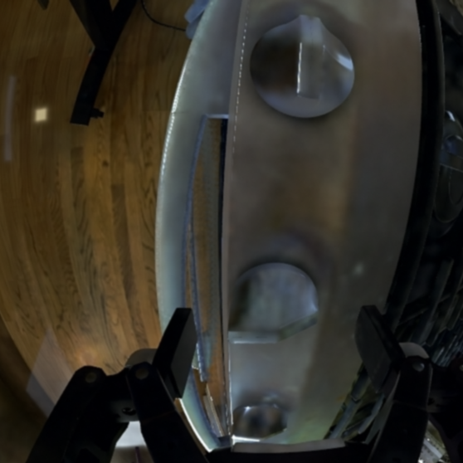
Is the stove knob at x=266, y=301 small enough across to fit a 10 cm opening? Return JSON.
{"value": true}

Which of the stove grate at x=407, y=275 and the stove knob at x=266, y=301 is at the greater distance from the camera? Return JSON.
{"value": "stove grate"}

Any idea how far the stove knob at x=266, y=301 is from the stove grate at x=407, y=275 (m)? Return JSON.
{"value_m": 0.096}

